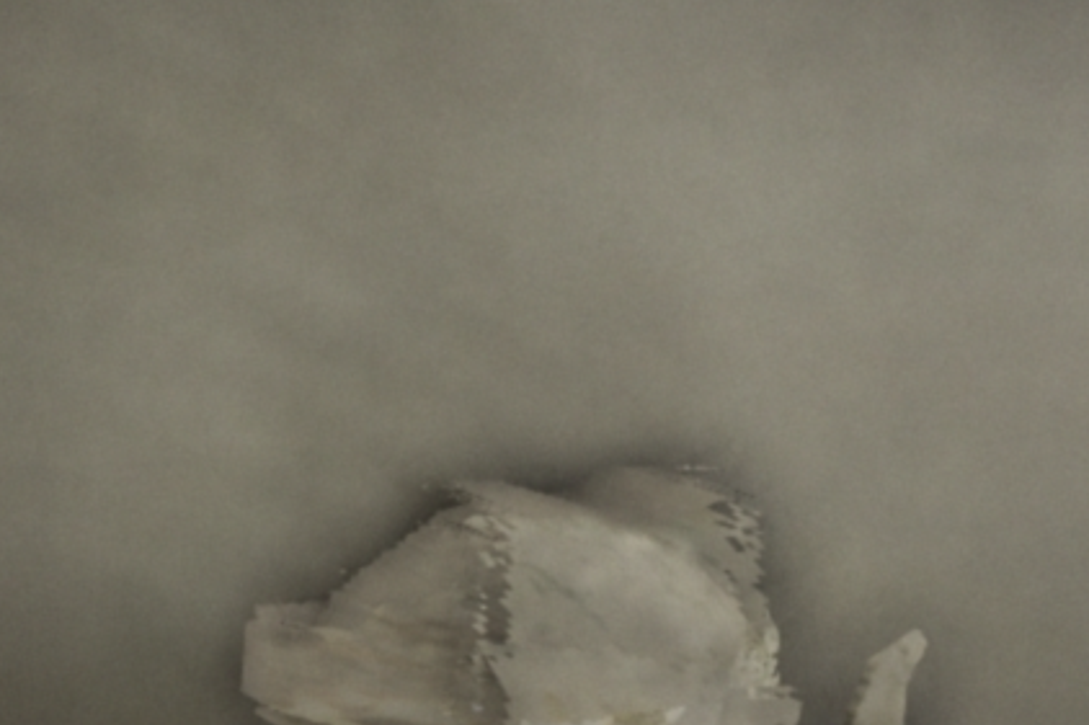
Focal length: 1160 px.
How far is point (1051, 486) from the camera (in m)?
0.12
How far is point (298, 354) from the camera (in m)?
0.12
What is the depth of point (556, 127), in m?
0.12
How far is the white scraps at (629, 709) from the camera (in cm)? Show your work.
True size ≈ 6.5 cm
Edge pixels: (256, 709), (905, 709)
Apparent size = 905 − 256 = 649 px
Depth = focal length × true size / apparent size = 1160 × 6.5 / 649 = 11.6 cm
